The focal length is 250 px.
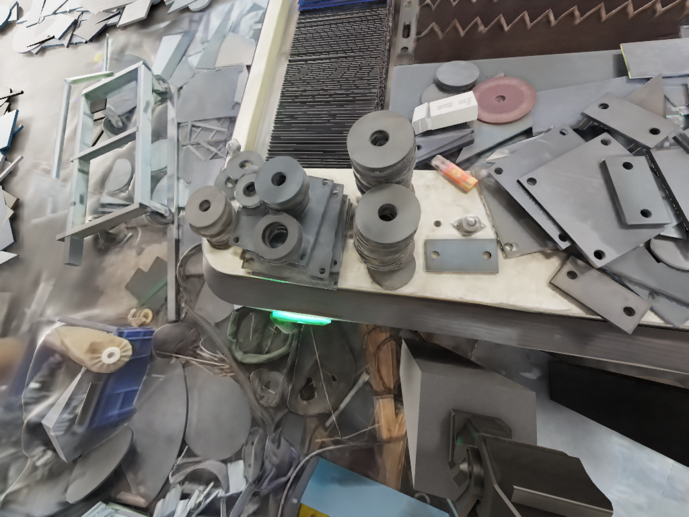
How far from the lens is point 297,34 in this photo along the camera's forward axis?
0.583 m

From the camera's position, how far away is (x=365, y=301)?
16.38 inches

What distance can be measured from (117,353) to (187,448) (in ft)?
1.782

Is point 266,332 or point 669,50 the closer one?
point 669,50

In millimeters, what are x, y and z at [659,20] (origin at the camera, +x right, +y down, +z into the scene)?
(560, -423, 448)

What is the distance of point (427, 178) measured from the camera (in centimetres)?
41.6

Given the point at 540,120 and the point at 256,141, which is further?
the point at 256,141

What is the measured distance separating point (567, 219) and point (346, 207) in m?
0.305

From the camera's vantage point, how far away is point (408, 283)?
0.381m

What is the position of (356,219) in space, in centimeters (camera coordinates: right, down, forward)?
(1.4, -4.5, 29.1)

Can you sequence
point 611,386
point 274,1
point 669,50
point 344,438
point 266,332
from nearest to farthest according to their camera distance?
point 669,50
point 274,1
point 611,386
point 344,438
point 266,332

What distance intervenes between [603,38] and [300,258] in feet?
2.339

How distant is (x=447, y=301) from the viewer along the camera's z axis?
0.384 metres

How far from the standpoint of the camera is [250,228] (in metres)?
0.420

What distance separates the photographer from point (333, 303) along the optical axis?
42.5 cm

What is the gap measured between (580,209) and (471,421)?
30.8cm

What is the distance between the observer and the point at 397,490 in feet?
3.219
